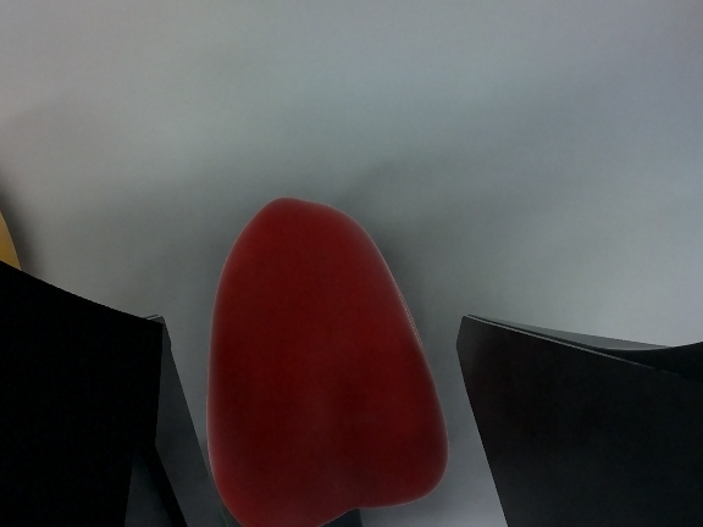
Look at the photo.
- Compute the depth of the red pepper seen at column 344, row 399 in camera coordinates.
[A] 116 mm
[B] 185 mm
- A
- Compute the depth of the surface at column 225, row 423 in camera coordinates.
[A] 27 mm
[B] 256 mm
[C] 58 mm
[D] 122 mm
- D
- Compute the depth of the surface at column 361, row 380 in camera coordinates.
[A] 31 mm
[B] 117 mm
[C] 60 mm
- B
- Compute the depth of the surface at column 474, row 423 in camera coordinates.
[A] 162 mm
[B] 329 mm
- A
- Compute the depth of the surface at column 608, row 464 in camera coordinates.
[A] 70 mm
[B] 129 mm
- A
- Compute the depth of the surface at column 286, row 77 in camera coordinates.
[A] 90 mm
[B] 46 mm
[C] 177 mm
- C
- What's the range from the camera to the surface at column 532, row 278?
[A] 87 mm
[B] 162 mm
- B
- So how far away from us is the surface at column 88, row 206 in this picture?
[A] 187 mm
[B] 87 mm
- A
